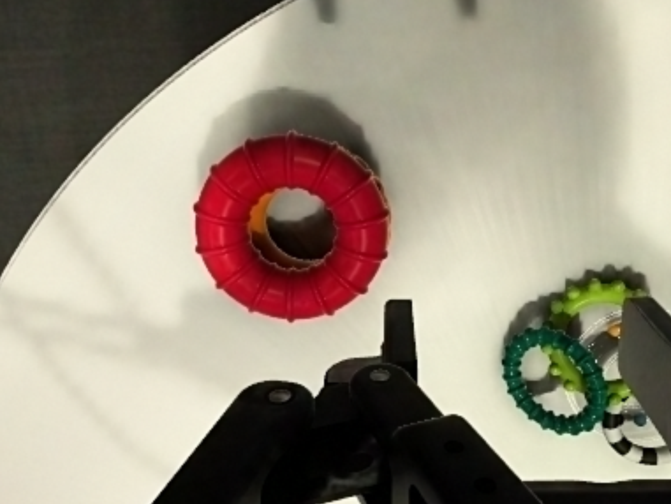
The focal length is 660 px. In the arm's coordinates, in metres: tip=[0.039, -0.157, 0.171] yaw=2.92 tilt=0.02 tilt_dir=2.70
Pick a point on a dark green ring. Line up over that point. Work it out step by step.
Dark green ring: at (513, 353)
Spot straight below the gripper: (444, 165)
Gap right in the image ≈ 0.039 m
Gap up in the image ≈ -0.106 m
Image right, in the arm's axes = (cos(yaw), sin(yaw)) = (cos(2.92), sin(2.92)) = (-0.976, 0.220)
Image up, in the arm's axes = (-sin(yaw), cos(yaw)) = (-0.220, -0.976)
Move = gap right · image right + gap up · image up = 0.039 · (-0.976, 0.220) + (-0.106) · (-0.220, -0.976) = (-0.015, 0.112) m
Target = tip + move = (0.039, -0.157) + (-0.015, 0.112) = (0.024, -0.045) m
Distance to move = √((-0.015)² + 0.112²) = 0.113 m
Lined up before the move (within 0.02 m)? 0.113 ≥ 0.02, so no
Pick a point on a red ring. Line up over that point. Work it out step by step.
Red ring: at (347, 268)
Spot straight below the gripper: (444, 165)
Gap right in the image ≈ -0.051 m
Gap up in the image ≈ -0.038 m
Image right, in the arm's axes = (cos(yaw), sin(yaw)) = (cos(2.92), sin(2.92)) = (-0.976, 0.220)
Image up, in the arm's axes = (-sin(yaw), cos(yaw)) = (-0.220, -0.976)
Move = gap right · image right + gap up · image up = -0.051 · (-0.976, 0.220) + (-0.038) · (-0.220, -0.976) = (0.058, 0.026) m
Target = tip + move = (0.039, -0.157) + (0.058, 0.026) = (0.097, -0.131) m
Distance to move = √(0.058² + 0.026²) = 0.064 m
Lined up before the move (within 0.02 m)? 0.064 ≥ 0.02, so no
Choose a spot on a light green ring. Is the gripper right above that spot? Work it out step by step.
Light green ring: at (555, 321)
Spot straight below the gripper: (444, 165)
Gap right in the image ≈ 0.062 m
Gap up in the image ≈ -0.088 m
Image right, in the arm's axes = (cos(yaw), sin(yaw)) = (cos(2.92), sin(2.92)) = (-0.976, 0.220)
Image up, in the arm's axes = (-sin(yaw), cos(yaw)) = (-0.220, -0.976)
Move = gap right · image right + gap up · image up = 0.062 · (-0.976, 0.220) + (-0.088) · (-0.220, -0.976) = (-0.041, 0.100) m
Target = tip + move = (0.039, -0.157) + (-0.041, 0.100) = (-0.002, -0.057) m
Distance to move = √((-0.041)² + 0.100²) = 0.108 m
Lined up (within 0.02 m)? 0.108 ≥ 0.02, so no
